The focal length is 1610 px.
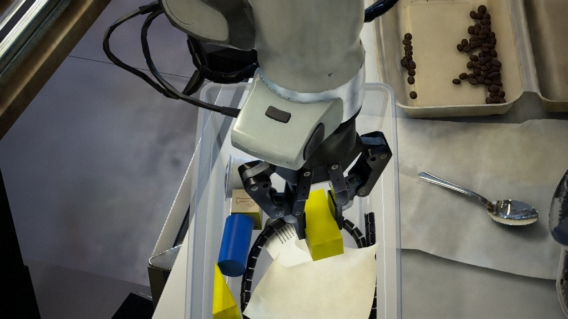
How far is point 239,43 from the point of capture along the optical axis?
127.4cm

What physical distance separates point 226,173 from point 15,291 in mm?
476

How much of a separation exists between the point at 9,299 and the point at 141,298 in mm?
529

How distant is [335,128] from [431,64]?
0.521 metres

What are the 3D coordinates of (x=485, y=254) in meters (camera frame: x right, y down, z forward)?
(0.205, 0.097, 1.642)

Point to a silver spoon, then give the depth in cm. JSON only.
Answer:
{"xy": [517, 210], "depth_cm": 167.4}

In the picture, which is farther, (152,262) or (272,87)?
(152,262)

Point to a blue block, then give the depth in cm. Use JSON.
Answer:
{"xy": [234, 242], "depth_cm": 161.7}

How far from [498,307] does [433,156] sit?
0.661 feet

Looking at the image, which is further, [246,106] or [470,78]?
[470,78]

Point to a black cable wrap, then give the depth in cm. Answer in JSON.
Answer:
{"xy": [249, 274], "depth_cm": 161.6}

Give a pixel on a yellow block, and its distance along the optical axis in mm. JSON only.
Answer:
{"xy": [226, 305], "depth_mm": 1567}

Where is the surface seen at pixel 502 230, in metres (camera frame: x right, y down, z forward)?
(0.225, 0.073, 1.665)

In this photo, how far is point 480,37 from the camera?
183.2 cm

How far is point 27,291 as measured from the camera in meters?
2.057

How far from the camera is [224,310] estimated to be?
1.566 m

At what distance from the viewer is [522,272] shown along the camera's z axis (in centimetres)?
162.3

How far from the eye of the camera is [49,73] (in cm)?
183.1

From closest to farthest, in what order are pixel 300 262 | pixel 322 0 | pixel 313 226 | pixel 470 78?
pixel 322 0
pixel 313 226
pixel 300 262
pixel 470 78

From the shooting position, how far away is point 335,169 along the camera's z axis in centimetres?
140.4

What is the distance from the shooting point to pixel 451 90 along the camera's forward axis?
5.867 ft
